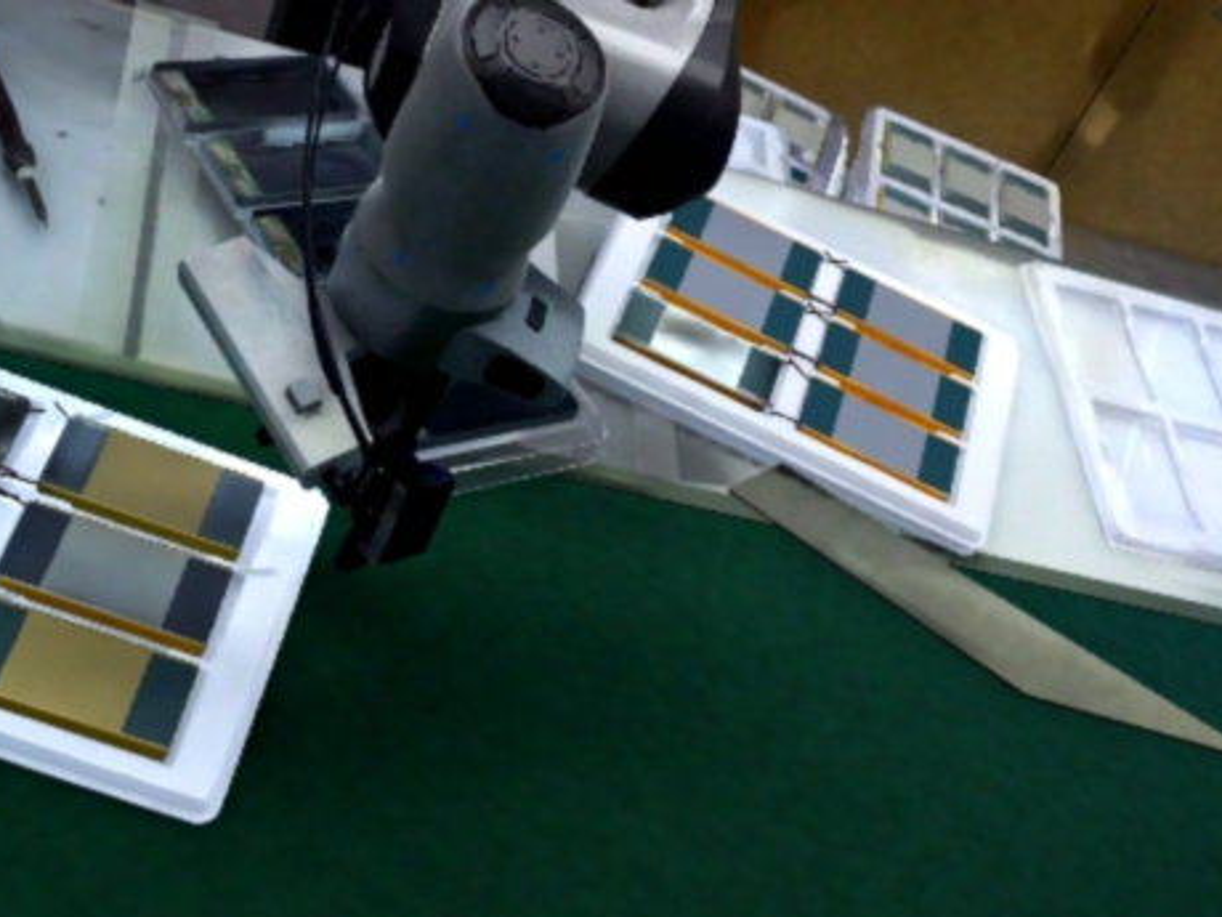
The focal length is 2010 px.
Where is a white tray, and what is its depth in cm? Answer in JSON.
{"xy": [1207, 431], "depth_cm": 165.5}
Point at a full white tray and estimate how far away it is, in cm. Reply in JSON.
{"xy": [59, 750], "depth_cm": 103.2}
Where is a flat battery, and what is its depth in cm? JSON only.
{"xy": [670, 325], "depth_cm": 144.2}
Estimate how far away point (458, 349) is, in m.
0.978
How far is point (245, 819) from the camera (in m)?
1.061
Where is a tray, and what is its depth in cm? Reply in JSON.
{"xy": [641, 240], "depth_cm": 150.3}
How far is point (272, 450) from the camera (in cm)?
125.1
